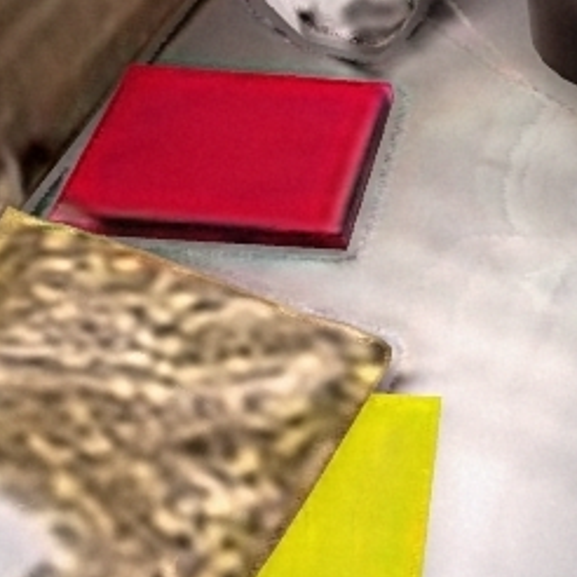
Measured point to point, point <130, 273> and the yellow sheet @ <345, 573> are 133 mm apart.
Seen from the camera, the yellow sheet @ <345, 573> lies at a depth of 306 mm.
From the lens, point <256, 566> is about 311 mm away.
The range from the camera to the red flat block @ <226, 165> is 411 mm.
